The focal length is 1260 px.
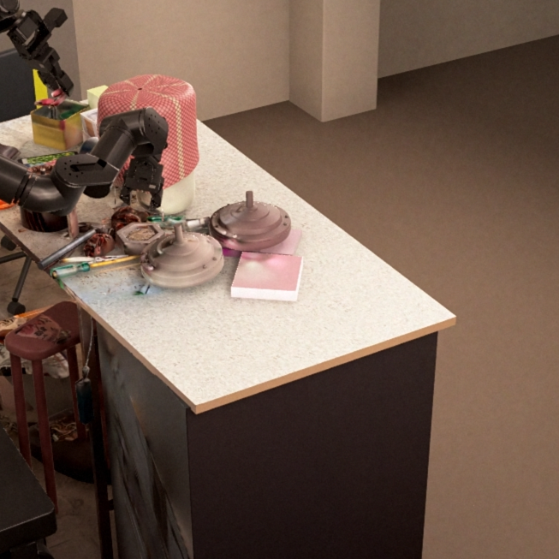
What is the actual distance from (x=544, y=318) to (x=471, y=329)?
0.263 m

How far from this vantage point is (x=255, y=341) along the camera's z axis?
8.908ft

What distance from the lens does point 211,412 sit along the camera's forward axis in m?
2.577

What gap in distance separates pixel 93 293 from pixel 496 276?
2037mm

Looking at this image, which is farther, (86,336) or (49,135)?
(49,135)

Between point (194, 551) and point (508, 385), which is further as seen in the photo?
point (508, 385)

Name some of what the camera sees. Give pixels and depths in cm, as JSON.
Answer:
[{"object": "large metal disc", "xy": [197, 251], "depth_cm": 290.9}, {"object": "stepped metal disc", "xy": [273, 227], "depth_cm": 300.3}, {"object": "dark red stool", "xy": [56, 321], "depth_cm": 330.7}, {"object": "green screwdriver", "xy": [57, 274], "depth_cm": 293.1}]

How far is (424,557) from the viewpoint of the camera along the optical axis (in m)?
3.317

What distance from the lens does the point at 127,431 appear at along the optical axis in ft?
9.577

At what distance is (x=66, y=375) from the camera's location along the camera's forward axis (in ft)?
11.988

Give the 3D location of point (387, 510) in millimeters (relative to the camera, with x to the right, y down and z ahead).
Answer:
(257, 551, 3014)

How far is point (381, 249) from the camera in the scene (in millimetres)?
4710

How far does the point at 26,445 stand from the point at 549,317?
6.105 feet

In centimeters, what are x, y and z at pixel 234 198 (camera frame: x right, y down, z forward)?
(-11.8, -21.2, 329.4)

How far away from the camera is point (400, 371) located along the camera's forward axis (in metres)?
2.815

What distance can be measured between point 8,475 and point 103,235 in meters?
0.665

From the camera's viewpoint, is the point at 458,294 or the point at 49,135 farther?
the point at 458,294

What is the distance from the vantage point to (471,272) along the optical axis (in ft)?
14.962
